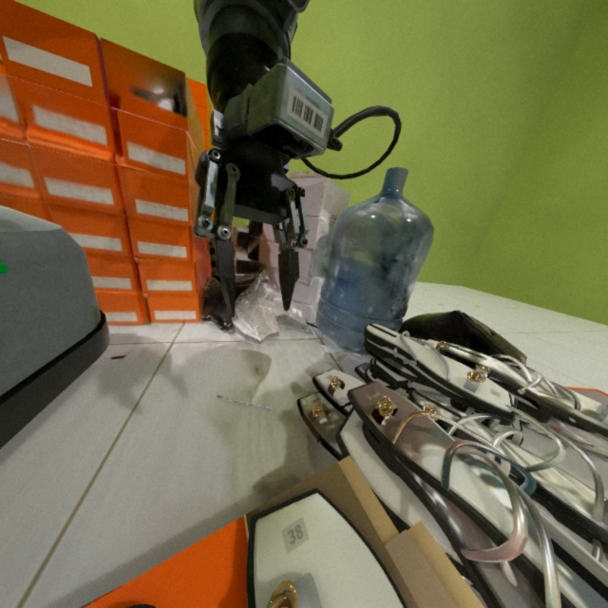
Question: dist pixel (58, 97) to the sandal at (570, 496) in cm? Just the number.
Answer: 92.5

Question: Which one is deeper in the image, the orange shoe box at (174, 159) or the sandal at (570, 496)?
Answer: orange shoe box

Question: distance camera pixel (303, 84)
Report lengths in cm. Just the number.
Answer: 9.8

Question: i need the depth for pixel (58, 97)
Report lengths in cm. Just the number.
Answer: 31.3

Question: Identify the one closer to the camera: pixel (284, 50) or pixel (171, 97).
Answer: pixel (284, 50)

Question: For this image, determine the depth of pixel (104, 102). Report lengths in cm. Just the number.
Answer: 32.9

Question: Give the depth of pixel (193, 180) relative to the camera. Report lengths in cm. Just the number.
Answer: 45.2

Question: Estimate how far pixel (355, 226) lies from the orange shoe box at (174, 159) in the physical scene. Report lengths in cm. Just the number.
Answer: 42.2

